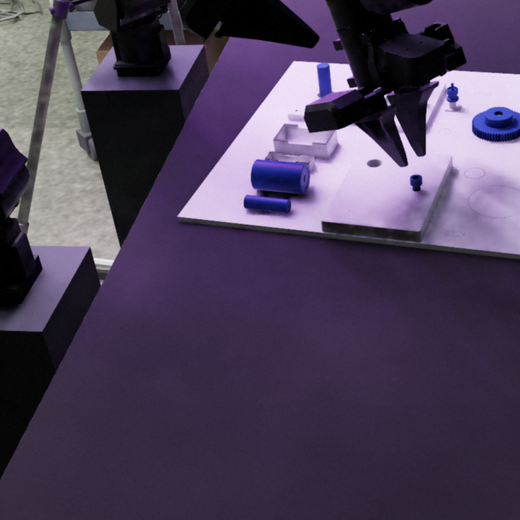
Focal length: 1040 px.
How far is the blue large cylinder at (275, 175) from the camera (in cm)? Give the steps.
True size ≈ 6.6 cm
Edges: (251, 173), (310, 179)
Apparent size = √((310 − 251)² + (179 − 173)²) = 59 px
Depth = focal length × true size / apparent size = 1040 × 6.6 / 59 = 116.3 cm
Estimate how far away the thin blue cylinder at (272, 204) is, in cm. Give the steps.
True size ≈ 5.2 cm
Edges: (243, 201), (290, 206)
Apparent size = √((290 − 243)² + (206 − 201)²) = 47 px
Depth = focal length × true size / apparent size = 1040 × 5.2 / 47 = 115.1 cm
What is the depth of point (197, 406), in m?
0.896
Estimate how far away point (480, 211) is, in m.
1.087
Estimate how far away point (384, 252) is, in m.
1.053
